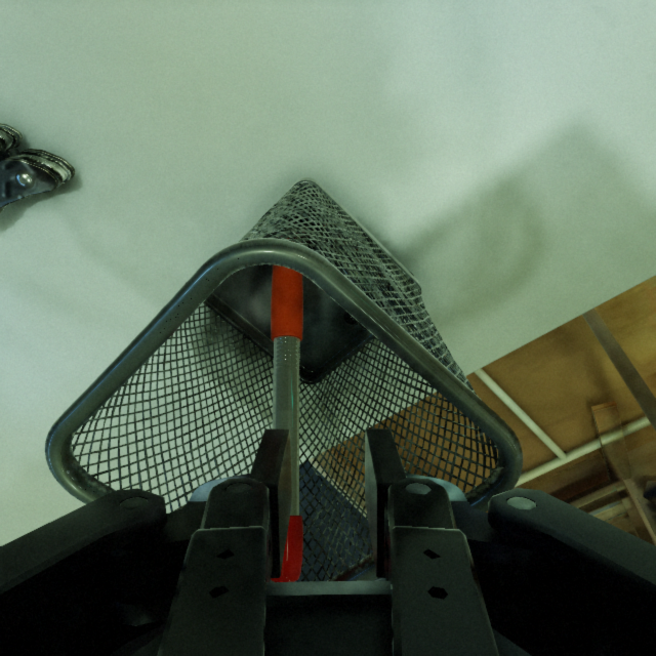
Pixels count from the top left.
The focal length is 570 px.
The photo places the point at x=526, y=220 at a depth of 22.6 centimeters.
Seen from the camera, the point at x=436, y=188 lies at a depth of 22.1 centimeters.
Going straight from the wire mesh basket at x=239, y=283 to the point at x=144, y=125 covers 7.0 centimeters.
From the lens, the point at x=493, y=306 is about 24.6 centimeters away.
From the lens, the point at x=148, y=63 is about 20.1 centimeters away.
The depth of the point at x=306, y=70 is 20.1 centimeters.
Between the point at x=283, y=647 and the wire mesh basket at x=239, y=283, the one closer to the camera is the point at x=283, y=647.
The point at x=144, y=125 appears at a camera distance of 21.2 centimeters.
